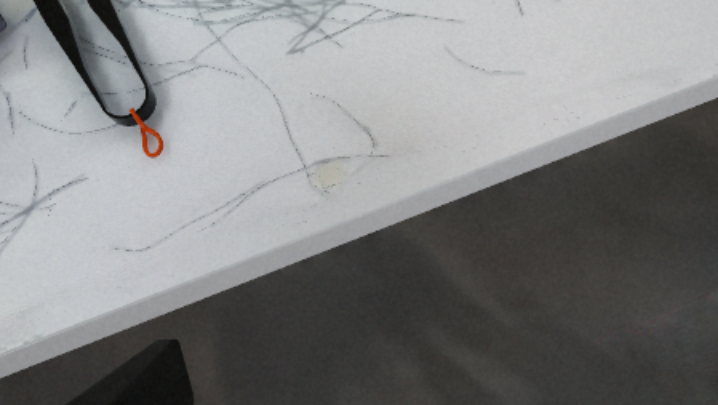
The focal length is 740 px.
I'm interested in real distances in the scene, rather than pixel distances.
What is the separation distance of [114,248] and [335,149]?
8.6 cm

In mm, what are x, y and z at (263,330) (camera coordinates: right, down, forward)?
(-124, 169, 1015)

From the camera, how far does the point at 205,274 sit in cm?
27.2

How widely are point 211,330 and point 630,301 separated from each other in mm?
560

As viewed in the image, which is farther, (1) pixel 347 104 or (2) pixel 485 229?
(2) pixel 485 229

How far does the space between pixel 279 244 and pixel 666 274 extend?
82.7 centimetres

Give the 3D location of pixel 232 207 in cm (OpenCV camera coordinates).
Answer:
(-4.5, 0.2, 27.8)

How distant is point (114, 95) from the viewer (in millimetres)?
298

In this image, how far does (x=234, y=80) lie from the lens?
294mm

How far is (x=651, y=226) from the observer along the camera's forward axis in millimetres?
987

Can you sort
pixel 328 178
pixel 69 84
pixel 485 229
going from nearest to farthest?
1. pixel 328 178
2. pixel 69 84
3. pixel 485 229

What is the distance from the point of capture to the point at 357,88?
0.286 m

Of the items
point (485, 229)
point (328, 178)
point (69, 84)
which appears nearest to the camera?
point (328, 178)

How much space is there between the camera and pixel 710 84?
27.1 cm

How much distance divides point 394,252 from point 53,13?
0.754m

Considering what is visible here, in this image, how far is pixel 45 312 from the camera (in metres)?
0.275

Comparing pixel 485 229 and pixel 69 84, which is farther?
pixel 485 229

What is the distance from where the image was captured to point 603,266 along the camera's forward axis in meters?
0.980

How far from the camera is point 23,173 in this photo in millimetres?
293

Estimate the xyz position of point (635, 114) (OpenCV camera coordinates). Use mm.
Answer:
(106, -34, 273)

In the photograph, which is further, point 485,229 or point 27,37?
point 485,229

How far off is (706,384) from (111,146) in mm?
865

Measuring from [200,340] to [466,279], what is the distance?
361 millimetres
